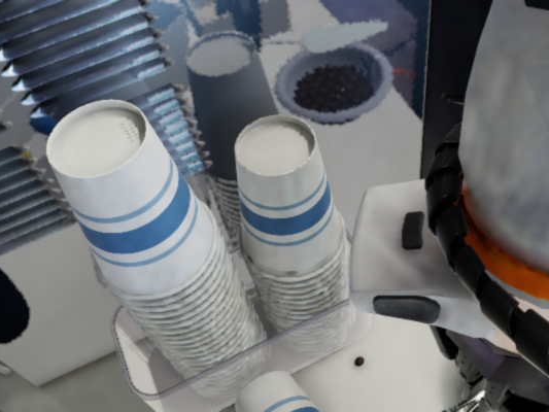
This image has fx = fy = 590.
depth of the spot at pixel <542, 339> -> 17.6 cm.
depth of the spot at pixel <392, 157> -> 57.3 cm.
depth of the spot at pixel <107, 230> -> 35.1 cm.
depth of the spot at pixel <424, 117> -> 54.8 cm.
